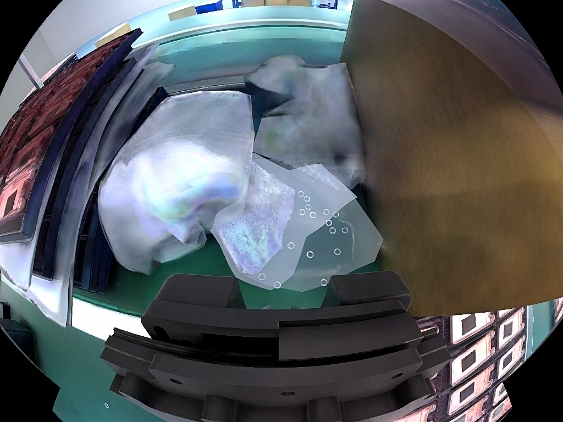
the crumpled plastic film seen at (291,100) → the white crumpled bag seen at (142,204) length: 0.229 m
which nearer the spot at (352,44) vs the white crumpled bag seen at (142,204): The white crumpled bag seen at (142,204)
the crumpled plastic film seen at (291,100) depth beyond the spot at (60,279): 0.157 m
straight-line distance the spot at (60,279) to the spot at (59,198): 0.081 m
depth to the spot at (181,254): 0.226 m
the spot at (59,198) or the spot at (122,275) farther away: The spot at (122,275)
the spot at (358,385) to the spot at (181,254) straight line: 0.241 m
